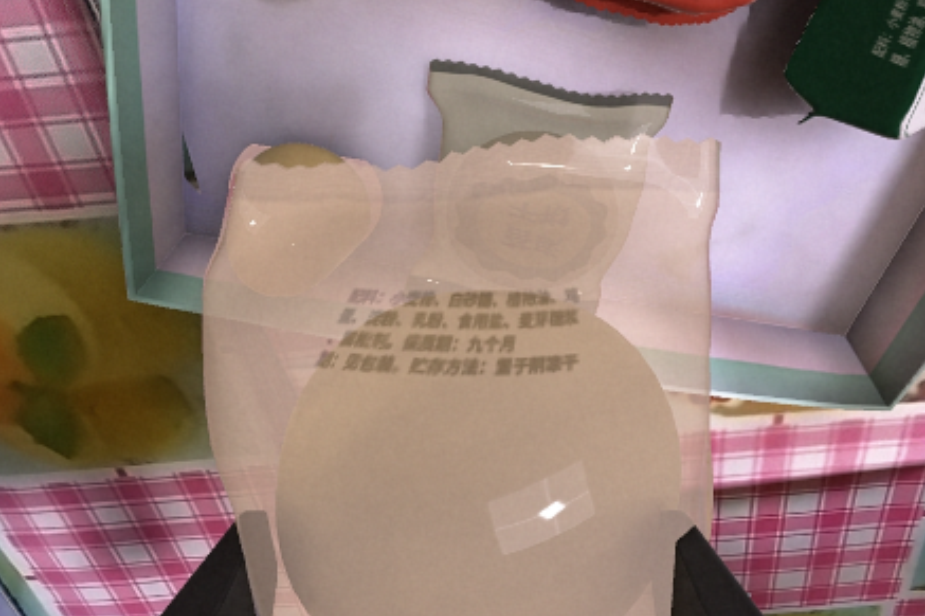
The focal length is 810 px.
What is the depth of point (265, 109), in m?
0.23
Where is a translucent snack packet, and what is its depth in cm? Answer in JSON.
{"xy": [513, 477], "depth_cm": 9.1}
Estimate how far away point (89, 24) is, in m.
0.21
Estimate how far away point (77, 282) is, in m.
0.26
